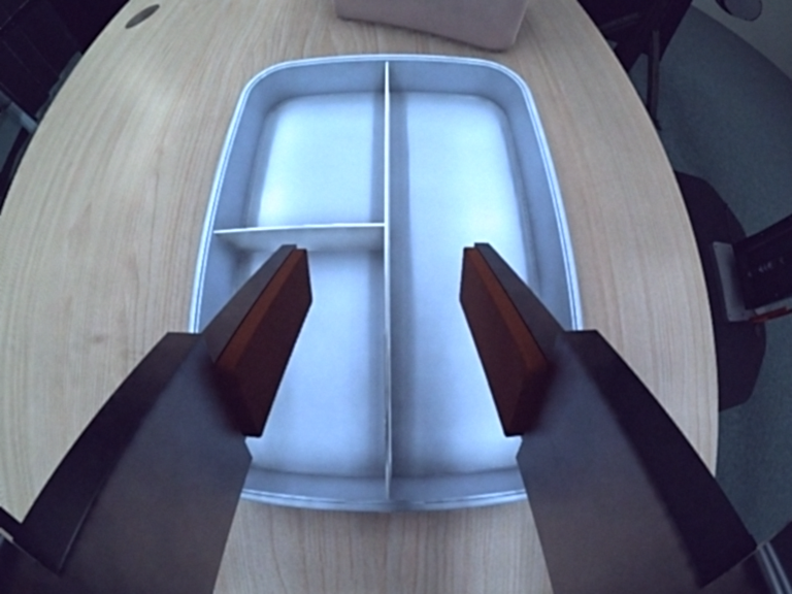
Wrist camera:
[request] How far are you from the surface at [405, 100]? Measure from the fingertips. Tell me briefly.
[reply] approx 14.5 cm
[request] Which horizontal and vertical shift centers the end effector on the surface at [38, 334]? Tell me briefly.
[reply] Translate 24.4 cm to the left and 5.5 cm down.
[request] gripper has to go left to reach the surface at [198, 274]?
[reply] Yes
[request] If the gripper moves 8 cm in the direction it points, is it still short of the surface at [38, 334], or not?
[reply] No
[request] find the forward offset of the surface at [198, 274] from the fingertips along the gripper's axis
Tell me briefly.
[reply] 3.7 cm or so.
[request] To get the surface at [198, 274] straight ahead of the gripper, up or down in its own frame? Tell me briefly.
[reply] The gripper should go down.
